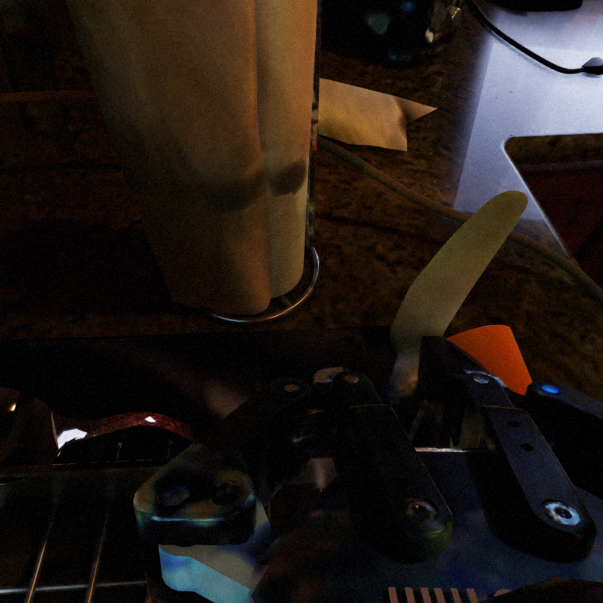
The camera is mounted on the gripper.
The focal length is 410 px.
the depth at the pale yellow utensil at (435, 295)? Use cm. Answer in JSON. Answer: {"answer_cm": 16.2}
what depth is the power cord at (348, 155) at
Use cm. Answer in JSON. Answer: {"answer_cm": 39.8}
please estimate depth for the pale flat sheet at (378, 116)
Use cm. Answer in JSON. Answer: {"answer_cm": 55.7}
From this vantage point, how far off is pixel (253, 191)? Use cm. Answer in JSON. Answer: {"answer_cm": 28.3}
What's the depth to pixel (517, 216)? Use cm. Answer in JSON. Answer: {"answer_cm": 14.0}
